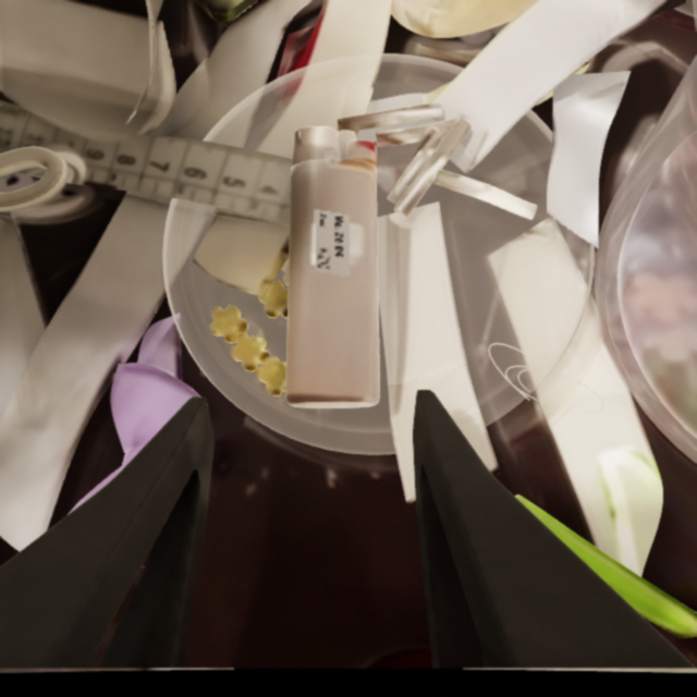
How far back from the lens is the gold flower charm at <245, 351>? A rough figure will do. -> The gold flower charm at <245, 351> sits about 17 cm away.
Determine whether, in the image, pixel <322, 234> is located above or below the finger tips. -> In the image, pixel <322, 234> is above the finger tips.
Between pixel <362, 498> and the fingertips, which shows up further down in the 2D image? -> In the 2D image, pixel <362, 498> appears further down.
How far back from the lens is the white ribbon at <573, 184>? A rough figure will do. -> The white ribbon at <573, 184> sits about 17 cm away.
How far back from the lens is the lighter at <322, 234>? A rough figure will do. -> The lighter at <322, 234> sits about 16 cm away.
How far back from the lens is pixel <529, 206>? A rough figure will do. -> Pixel <529, 206> sits about 17 cm away.
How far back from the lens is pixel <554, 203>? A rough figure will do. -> Pixel <554, 203> sits about 17 cm away.
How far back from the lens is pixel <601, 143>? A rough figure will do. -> Pixel <601, 143> sits about 17 cm away.
